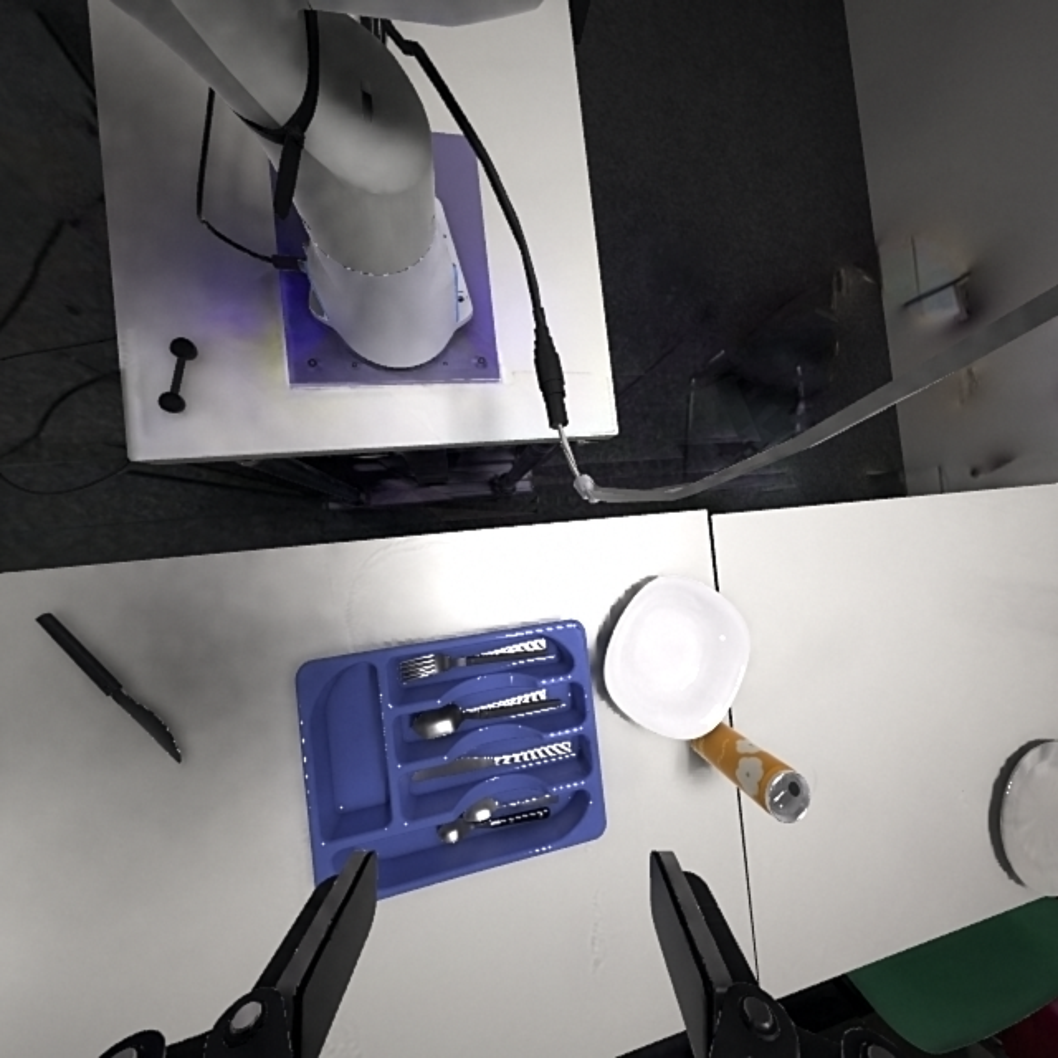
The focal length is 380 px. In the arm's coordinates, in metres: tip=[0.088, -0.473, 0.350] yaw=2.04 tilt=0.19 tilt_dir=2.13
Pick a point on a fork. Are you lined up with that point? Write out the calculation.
Fork: at (440, 663)
Spot straight below the gripper: (470, 621)
Gap right in the picture ≈ -0.039 m
Gap up in the picture ≈ -0.051 m
Picture right, in the arm's axes = (cos(yaw), sin(yaw)) = (cos(2.04), sin(2.04)) = (-0.452, 0.892)
Picture up, in the arm's axes = (-sin(yaw), cos(yaw)) = (-0.892, -0.452)
Move = gap right × picture right + gap up × picture up = -0.039 × (-0.452, 0.892) + (-0.051) × (-0.892, -0.452) = (0.063, -0.012) m
Goal = tip + move = (0.088, -0.473) + (0.063, -0.012) = (0.151, -0.485) m
Length of the move = √(0.063² + (-0.012)²) = 0.064 m
Lined up (within 0.02 m)? 0.064 ≥ 0.02, so no
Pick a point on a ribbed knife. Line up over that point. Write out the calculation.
Ribbed knife: at (470, 766)
Spot straight below the gripper: (470, 621)
Gap right in the picture ≈ 0.000 m
Gap up in the picture ≈ -0.186 m
Picture right, in the arm's axes = (cos(yaw), sin(yaw)) = (cos(2.04), sin(2.04)) = (-0.452, 0.892)
Picture up, in the arm's axes = (-sin(yaw), cos(yaw)) = (-0.892, -0.452)
Move = gap right × picture right + gap up × picture up = 0.000 × (-0.452, 0.892) + (-0.186) × (-0.892, -0.452) = (0.166, 0.084) m
Goal = tip + move = (0.088, -0.473) + (0.166, 0.084) = (0.254, -0.389) m
Length of the move = √(0.166² + 0.084²) = 0.186 m
Already lined up (within 0.02 m)? 0.186 ≥ 0.02, so no
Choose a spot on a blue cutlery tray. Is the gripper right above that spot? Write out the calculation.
Blue cutlery tray: at (361, 739)
Spot straight below the gripper: (470, 621)
Gap right in the picture ≈ -0.135 m
Gap up in the picture ≈ -0.141 m
Picture right, in the arm's axes = (cos(yaw), sin(yaw)) = (cos(2.04), sin(2.04)) = (-0.452, 0.892)
Picture up, in the arm's axes = (-sin(yaw), cos(yaw)) = (-0.892, -0.452)
Move = gap right × picture right + gap up × picture up = -0.135 × (-0.452, 0.892) + (-0.141) × (-0.892, -0.452) = (0.187, -0.057) m
Goal = tip + move = (0.088, -0.473) + (0.187, -0.057) = (0.275, -0.530) m
Length of the move = √(0.187² + (-0.057)²) = 0.195 m
Lined up (within 0.02 m)? 0.195 ≥ 0.02, so no
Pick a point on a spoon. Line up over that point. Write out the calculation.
Spoon: at (437, 721)
Spot straight below the gripper: (470, 621)
Gap right in the picture ≈ -0.042 m
Gap up in the picture ≈ -0.123 m
Picture right, in the arm's axes = (cos(yaw), sin(yaw)) = (cos(2.04), sin(2.04)) = (-0.452, 0.892)
Picture up, in the arm's axes = (-sin(yaw), cos(yaw)) = (-0.892, -0.452)
Move = gap right × picture right + gap up × picture up = -0.042 × (-0.452, 0.892) + (-0.123) × (-0.892, -0.452) = (0.129, 0.018) m
Goal = tip + move = (0.088, -0.473) + (0.129, 0.018) = (0.217, -0.455) m
Length of the move = √(0.129² + 0.018²) = 0.130 m
Already lined up (within 0.02 m)? 0.130 ≥ 0.02, so no
